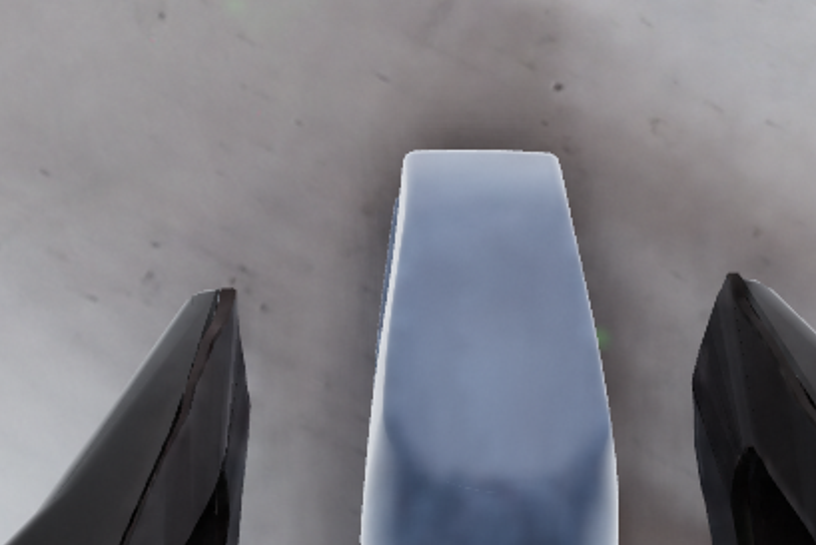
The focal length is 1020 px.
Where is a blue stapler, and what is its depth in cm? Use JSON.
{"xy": [515, 518], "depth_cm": 9.2}
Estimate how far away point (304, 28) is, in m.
0.15
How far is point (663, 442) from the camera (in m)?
0.14
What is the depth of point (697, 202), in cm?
15.0
